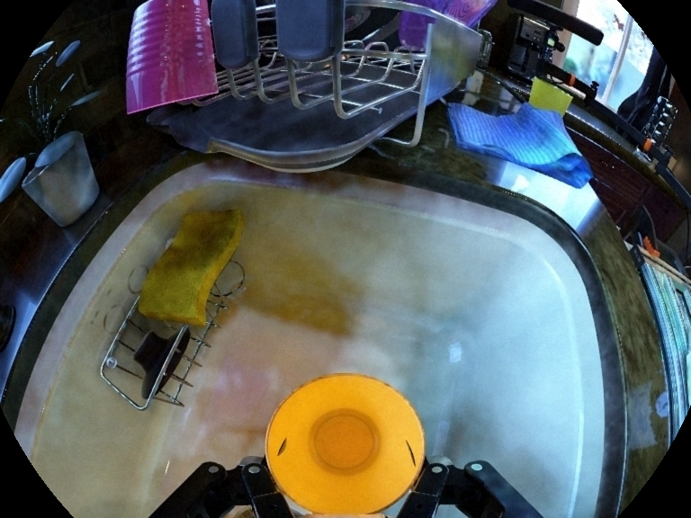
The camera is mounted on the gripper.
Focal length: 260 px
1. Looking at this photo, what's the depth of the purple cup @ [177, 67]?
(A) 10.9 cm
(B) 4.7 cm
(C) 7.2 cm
A
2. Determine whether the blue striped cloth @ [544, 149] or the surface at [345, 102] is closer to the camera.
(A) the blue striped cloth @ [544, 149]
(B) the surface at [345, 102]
B
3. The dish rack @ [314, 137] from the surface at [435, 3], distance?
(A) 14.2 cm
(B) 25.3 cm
A
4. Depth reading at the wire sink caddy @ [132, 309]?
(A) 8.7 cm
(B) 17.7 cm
B
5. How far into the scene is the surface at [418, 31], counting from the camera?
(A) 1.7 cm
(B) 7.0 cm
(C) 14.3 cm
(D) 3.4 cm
C
